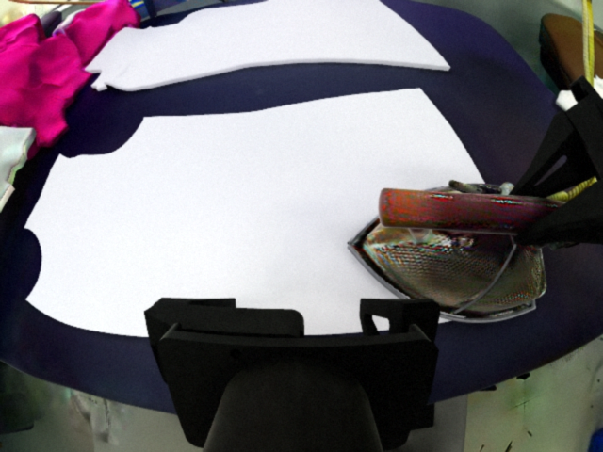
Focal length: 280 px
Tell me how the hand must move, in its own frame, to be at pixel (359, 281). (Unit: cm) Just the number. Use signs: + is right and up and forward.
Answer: 5.3, 0.4, 4.5
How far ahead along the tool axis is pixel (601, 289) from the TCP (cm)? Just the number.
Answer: 1.4
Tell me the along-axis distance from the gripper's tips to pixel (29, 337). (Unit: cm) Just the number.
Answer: 0.7
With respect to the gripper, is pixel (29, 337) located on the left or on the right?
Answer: left
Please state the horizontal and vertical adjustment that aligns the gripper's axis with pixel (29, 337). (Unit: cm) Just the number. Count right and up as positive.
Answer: -34.6, -8.6
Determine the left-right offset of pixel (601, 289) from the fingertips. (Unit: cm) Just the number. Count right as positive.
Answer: 41.4
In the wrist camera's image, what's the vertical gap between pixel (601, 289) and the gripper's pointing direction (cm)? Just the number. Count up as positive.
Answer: -3.1
